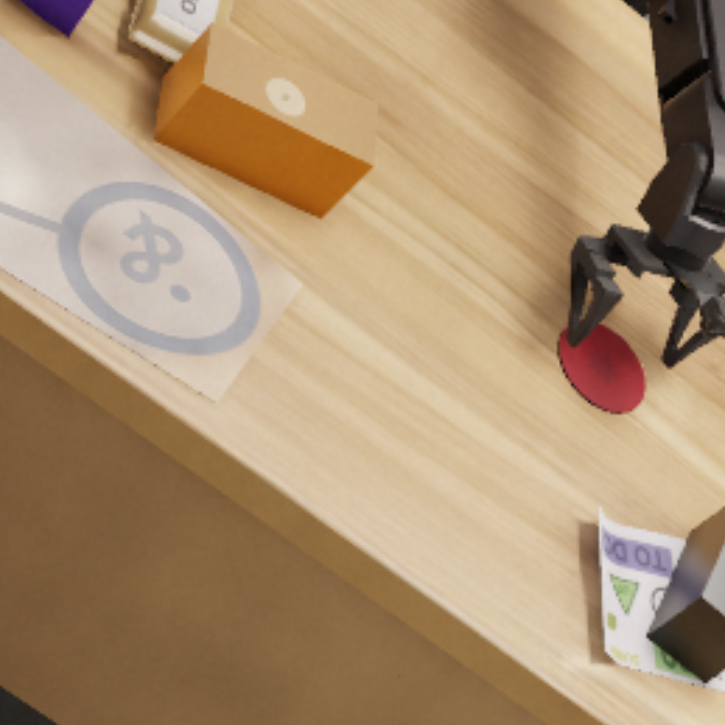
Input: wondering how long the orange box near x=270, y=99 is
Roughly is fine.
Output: 18 cm
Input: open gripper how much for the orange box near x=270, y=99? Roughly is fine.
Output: 10 cm
